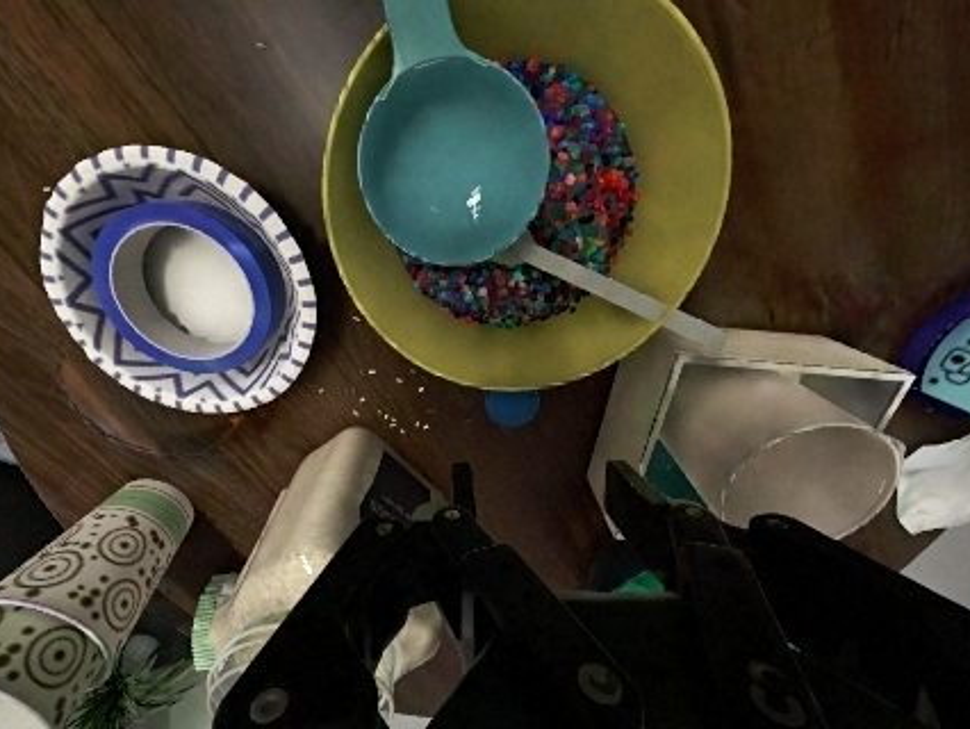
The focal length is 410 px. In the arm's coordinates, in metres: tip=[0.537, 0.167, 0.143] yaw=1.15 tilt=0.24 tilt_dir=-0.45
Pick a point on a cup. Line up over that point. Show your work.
Cup: pixel (108, 547)
Going straight down, the gripper lands at: (511, 395)
Gap right in the picture ≈ -0.255 m
Gap up in the picture ≈ -0.108 m
Picture right, in the arm's axes = (cos(yaw), sin(yaw)) = (cos(1.15), sin(1.15)) = (0.408, 0.913)
Picture up, in the arm's axes = (-sin(yaw), cos(yaw)) = (-0.913, 0.408)
Move = gap right × picture right + gap up × picture up = -0.255 × (0.408, 0.913) + (-0.108) × (-0.913, 0.408) = (-0.005, -0.277) m
Goal = tip + move = (0.537, 0.167) + (-0.005, -0.277) = (0.532, -0.110) m
Length of the move = √((-0.005)² + (-0.277)²) = 0.277 m
Already lined up (within 0.02 m)? 0.277 ≥ 0.02, so no
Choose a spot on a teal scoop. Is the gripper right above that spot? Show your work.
Teal scoop: pixel (442, 162)
Going straight down, the gripper lands at: (511, 395)
Gap right in the picture ≈ -0.038 m
Gap up in the picture ≈ 0.116 m
Picture right, in the arm's axes = (cos(yaw), sin(yaw)) = (cos(1.15), sin(1.15)) = (0.408, 0.913)
Picture up, in the arm's axes = (-sin(yaw), cos(yaw)) = (-0.913, 0.408)
Move = gap right × picture right + gap up × picture up = -0.038 × (0.408, 0.913) + 0.116 × (-0.913, 0.408) = (-0.121, 0.013) m
Goal = tip + move = (0.537, 0.167) + (-0.121, 0.013) = (0.416, 0.180) m
Length of the move = √((-0.121)² + 0.013²) = 0.122 m
Lined up (within 0.02 m)? 0.122 ≥ 0.02, so no
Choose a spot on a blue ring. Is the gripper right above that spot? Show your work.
Blue ring: pixel (169, 347)
Going straight down, the gripper lands at: (511, 395)
Gap right in the picture ≈ -0.204 m
Gap up in the picture ≈ 0.016 m
Picture right, in the arm's axes = (cos(yaw), sin(yaw)) = (cos(1.15), sin(1.15)) = (0.408, 0.913)
Picture up, in the arm's axes = (-sin(yaw), cos(yaw)) = (-0.913, 0.408)
Move = gap right × picture right + gap up × picture up = -0.204 × (0.408, 0.913) + 0.016 × (-0.913, 0.408) = (-0.098, -0.180) m
Goal = tip + move = (0.537, 0.167) + (-0.098, -0.180) = (0.439, -0.013) m
Length of the move = √((-0.098)² + (-0.180)²) = 0.205 m
Lined up (within 0.02 m)? 0.205 ≥ 0.02, so no
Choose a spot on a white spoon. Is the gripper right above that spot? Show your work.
White spoon: pixel (522, 247)
Going straight down, the gripper lands at: (511, 395)
Gap right in the picture ≈ 0.003 m
Gap up in the picture ≈ 0.076 m
Picture right, in the arm's axes = (cos(yaw), sin(yaw)) = (cos(1.15), sin(1.15)) = (0.408, 0.913)
Picture up, in the arm's axes = (-sin(yaw), cos(yaw)) = (-0.913, 0.408)
Move = gap right × picture right + gap up × picture up = 0.003 × (0.408, 0.913) + 0.076 × (-0.913, 0.408) = (-0.068, 0.034) m
Goal = tip + move = (0.537, 0.167) + (-0.068, 0.034) = (0.469, 0.201) m
Length of the move = √((-0.068)² + 0.034²) = 0.076 m
Lined up (within 0.02 m)? 0.076 ≥ 0.02, so no
